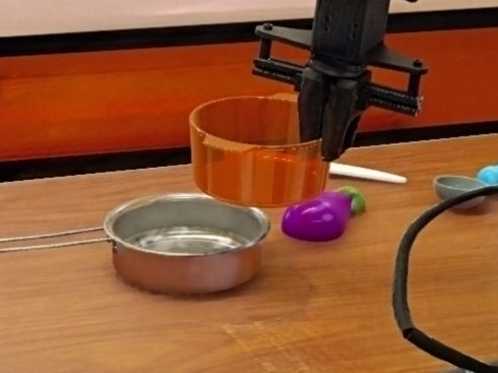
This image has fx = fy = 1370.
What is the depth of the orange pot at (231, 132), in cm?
79.7
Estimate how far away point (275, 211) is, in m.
0.912
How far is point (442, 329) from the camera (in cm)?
74.7
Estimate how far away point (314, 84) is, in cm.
75.3
